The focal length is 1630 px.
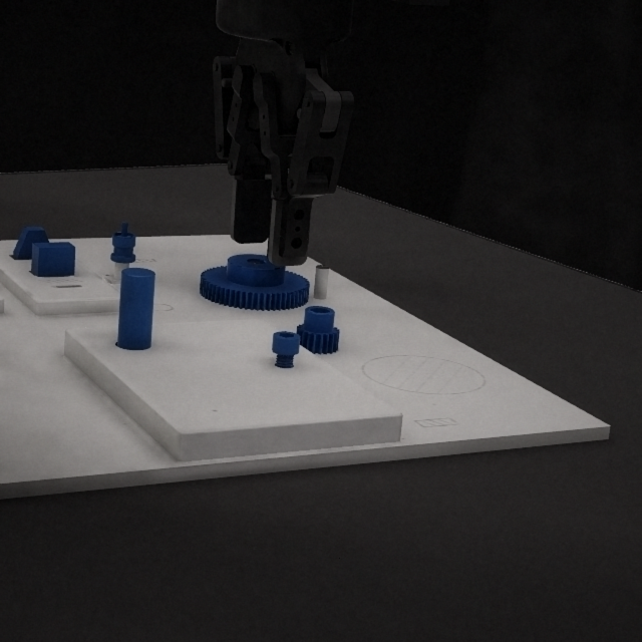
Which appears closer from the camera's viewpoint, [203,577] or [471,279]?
[203,577]

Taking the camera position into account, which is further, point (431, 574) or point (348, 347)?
point (348, 347)

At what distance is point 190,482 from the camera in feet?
2.201

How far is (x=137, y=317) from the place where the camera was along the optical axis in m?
0.766

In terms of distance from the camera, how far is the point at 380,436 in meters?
0.711

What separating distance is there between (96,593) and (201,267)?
444mm

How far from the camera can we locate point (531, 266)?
1100 mm

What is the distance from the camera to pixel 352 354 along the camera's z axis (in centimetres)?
84.2

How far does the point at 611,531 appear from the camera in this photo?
0.660 metres

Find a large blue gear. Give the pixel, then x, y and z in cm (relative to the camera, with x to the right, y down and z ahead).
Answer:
[220,288], at (-5.6, -1.8, 90.9)

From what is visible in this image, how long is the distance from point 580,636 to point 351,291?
0.426 metres

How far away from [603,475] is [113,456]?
21.6cm

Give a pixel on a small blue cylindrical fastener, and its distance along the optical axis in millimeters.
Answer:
(285, 346), 759 millimeters

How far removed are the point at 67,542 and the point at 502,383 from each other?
286 millimetres

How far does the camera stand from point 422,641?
0.551 metres

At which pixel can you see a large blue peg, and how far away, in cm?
(135, 317), 76.6 cm

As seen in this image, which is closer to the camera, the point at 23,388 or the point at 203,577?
the point at 203,577

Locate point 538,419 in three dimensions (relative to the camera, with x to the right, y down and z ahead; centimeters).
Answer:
(10.2, 4.6, 76.7)

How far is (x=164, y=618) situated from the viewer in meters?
0.550

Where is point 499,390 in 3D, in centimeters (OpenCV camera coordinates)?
(8.8, 3.4, 80.5)

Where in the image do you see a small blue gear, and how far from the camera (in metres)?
[318,338], 0.836 metres
